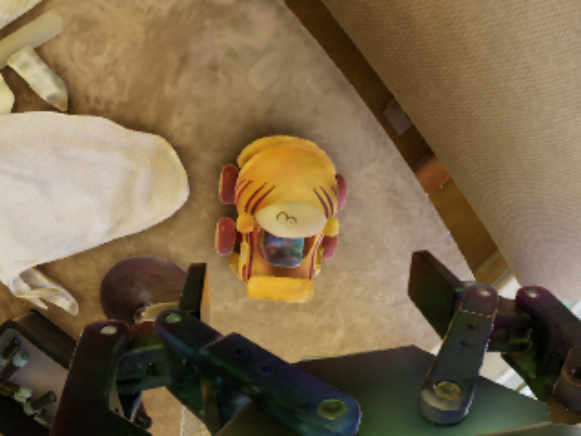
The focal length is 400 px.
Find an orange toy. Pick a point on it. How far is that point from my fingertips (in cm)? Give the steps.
Where the fingertips would meet: at (307, 266), depth ≈ 17.3 cm
Orange toy: at (274, 221), depth ≈ 26.8 cm
Forward = object depth - fingertip depth = 26.8 - 17.3 = 9.5 cm
Right of the fingertips ≈ -1.0 cm
Down from the fingertips ≈ -1.3 cm
Straight-line distance = √(forward² + right² + down²) = √(9.5² + (-1.0)² + (-1.3)²) = 9.6 cm
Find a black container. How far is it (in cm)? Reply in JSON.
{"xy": [10, 418], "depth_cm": 35.2}
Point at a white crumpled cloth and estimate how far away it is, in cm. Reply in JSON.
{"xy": [86, 181], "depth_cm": 27.9}
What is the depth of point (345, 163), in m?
0.331
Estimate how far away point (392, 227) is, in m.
0.353
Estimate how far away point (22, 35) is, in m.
0.272
